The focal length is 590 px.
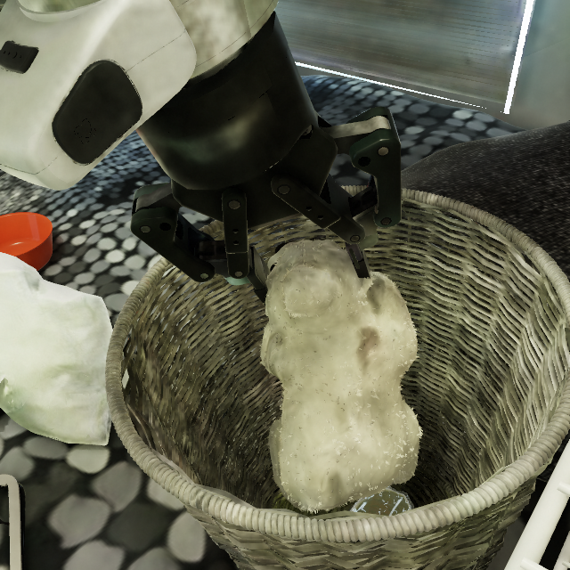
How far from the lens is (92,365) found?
24.99 inches

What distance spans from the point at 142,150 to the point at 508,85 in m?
0.763

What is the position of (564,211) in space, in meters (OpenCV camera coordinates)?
(0.311, -0.082, 0.656)

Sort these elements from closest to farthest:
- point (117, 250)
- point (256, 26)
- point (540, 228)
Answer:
point (256, 26) → point (540, 228) → point (117, 250)

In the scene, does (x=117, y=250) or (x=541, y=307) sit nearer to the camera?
(x=541, y=307)

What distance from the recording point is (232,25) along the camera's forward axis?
0.642 ft

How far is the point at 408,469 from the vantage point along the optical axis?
387 mm

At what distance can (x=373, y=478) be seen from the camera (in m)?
0.347

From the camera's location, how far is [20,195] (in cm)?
101.4

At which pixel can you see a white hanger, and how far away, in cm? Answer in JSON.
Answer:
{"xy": [15, 501], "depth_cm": 53.5}

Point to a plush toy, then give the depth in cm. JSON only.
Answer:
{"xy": [350, 388], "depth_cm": 33.7}

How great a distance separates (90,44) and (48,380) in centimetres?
51.2

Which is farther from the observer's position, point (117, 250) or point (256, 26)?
point (117, 250)

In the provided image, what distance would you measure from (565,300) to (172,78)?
0.815 ft

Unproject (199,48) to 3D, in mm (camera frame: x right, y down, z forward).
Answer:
(-28, -78, 194)

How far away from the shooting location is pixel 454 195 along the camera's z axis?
0.695 meters

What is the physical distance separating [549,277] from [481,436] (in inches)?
6.75

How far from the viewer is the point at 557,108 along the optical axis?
1.228m

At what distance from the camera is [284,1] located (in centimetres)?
147.3
